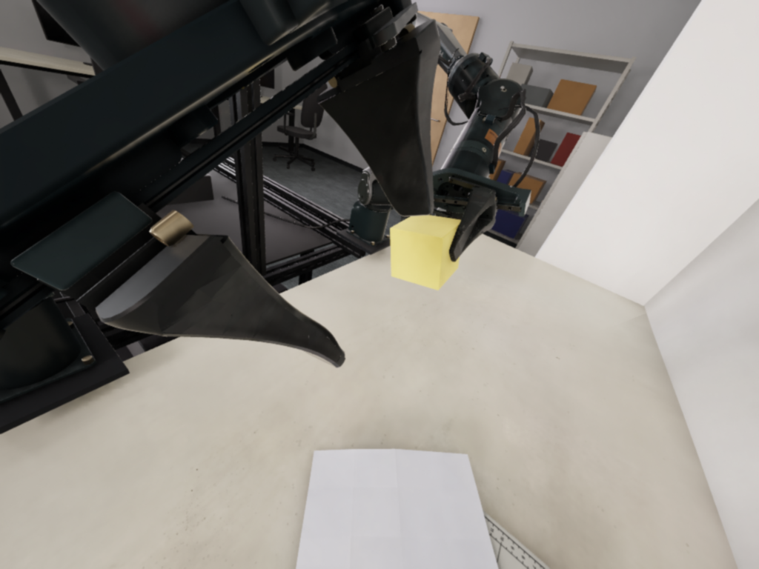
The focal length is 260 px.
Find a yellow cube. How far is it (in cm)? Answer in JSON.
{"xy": [410, 254], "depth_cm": 27.6}
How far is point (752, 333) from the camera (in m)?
0.473
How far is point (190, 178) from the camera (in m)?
0.062
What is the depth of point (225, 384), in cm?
33.9
